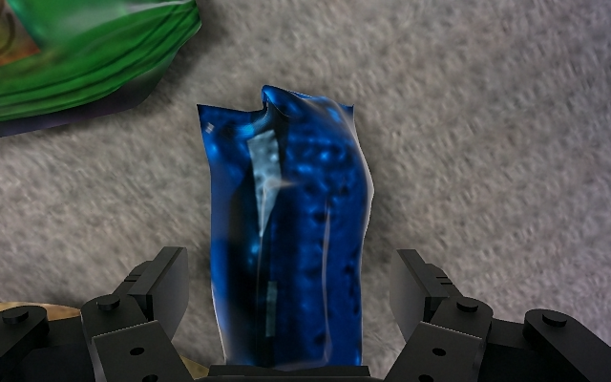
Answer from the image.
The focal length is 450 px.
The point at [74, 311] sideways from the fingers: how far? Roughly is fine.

3 in left

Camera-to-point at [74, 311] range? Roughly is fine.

about 6 in

